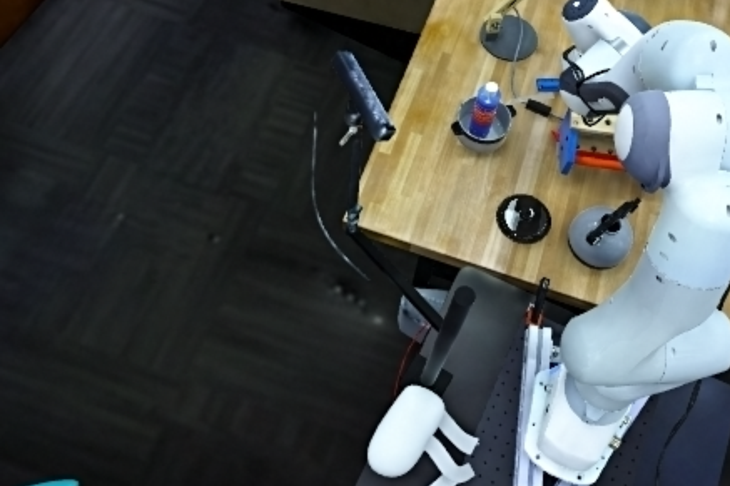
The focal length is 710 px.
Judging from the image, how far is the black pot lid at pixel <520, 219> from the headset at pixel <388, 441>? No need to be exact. Roughly 2 ft.
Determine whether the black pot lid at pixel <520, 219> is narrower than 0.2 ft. No.
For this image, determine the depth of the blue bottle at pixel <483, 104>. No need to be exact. Roughly 5 ft.
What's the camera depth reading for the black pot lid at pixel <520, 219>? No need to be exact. Roughly 5 ft.
